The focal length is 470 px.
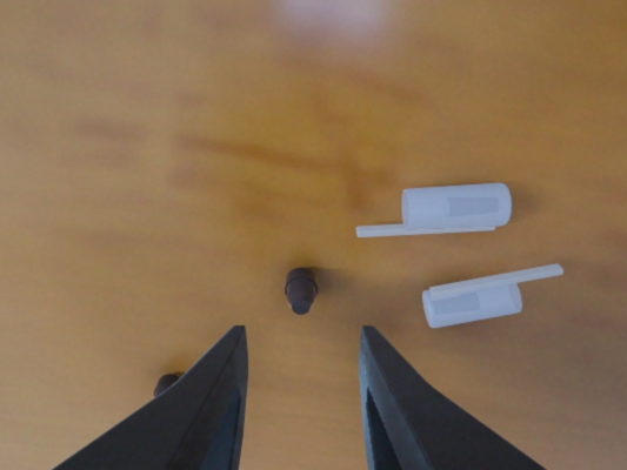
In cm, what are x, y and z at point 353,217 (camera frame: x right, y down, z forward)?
(1.0, -0.4, 12.3)

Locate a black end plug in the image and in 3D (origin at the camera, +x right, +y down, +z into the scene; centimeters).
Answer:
(301,287), at (-0.3, 1.4, 12.1)

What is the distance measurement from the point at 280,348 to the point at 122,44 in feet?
0.308

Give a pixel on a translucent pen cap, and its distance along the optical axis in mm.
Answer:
[446,207], 110 mm

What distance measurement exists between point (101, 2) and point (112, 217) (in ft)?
0.169

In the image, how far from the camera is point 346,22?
3.93 inches

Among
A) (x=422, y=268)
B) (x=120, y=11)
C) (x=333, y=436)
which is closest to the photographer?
(x=120, y=11)

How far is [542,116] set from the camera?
110mm

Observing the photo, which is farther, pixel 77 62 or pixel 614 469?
pixel 614 469

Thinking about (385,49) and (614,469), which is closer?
(385,49)

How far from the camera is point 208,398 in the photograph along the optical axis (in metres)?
0.076

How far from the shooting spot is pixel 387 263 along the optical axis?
130 millimetres

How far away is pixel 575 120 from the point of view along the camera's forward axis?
0.364ft

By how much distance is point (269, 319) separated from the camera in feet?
0.455

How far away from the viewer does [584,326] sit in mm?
141

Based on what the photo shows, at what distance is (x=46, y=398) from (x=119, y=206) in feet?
0.267

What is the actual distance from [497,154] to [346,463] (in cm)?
12.3

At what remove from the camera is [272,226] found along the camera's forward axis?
12.3cm

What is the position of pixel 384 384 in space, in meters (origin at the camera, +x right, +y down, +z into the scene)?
(0.013, 0.027, 0.084)
